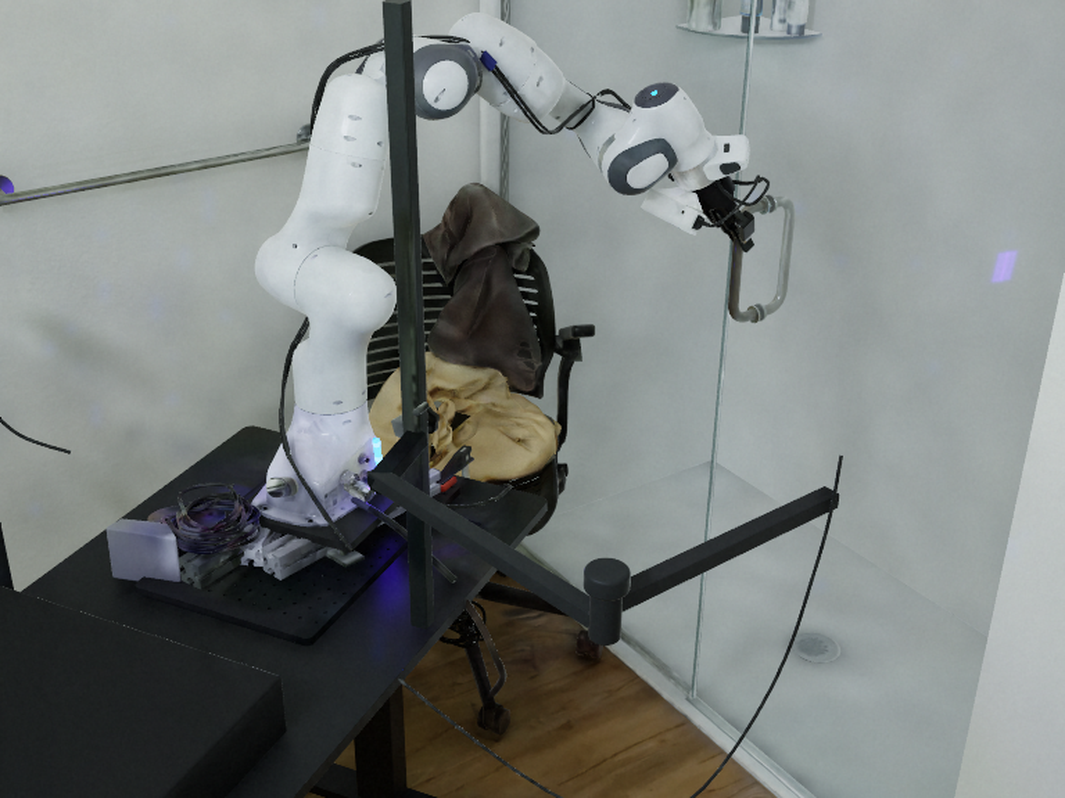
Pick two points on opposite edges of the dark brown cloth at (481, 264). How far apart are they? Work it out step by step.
Physical span ≈ 38.1 cm
Edge pixels: (481, 184), (483, 366)
Span in pixels = √((483 - 481)² + (366 - 184)²) = 182 px
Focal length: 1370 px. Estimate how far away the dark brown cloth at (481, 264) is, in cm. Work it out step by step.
Depth = focal length × physical span / span in pixels = 1370 × 38.1 / 182 = 286.8 cm
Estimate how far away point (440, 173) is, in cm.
295.1
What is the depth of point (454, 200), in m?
2.85
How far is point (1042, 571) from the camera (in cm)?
181.5
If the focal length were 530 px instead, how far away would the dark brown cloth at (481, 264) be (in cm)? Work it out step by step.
Depth = focal length × physical span / span in pixels = 530 × 38.1 / 182 = 111.0 cm
